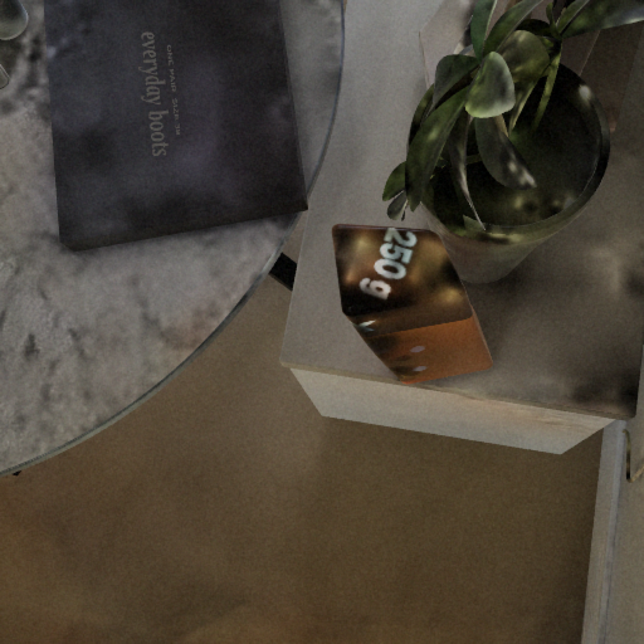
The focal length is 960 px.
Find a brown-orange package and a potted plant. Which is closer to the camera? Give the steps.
Brown-orange package: pixel (413, 335), depth ≈ 92.6 cm
Potted plant: pixel (506, 108), depth ≈ 62.2 cm
Comparison: 62.2 < 92.6
Closer: potted plant
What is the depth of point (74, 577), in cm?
167.5
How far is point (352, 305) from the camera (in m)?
0.84
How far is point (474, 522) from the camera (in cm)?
163.8
